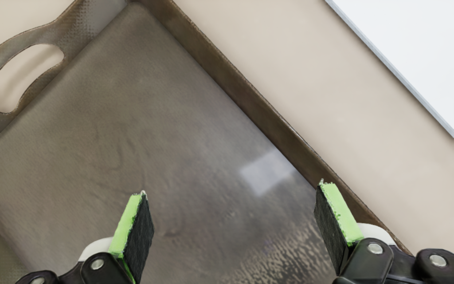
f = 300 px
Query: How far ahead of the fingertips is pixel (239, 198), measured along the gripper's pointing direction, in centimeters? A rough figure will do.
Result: 7 cm
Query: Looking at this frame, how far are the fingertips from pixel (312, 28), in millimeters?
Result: 170 mm
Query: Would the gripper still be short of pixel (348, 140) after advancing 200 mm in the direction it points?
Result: no
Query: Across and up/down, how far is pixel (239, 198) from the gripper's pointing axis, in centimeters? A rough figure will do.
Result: right 1 cm / down 6 cm
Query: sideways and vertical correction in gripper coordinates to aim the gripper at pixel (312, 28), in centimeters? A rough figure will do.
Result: right 7 cm / up 7 cm
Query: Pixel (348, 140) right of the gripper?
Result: yes
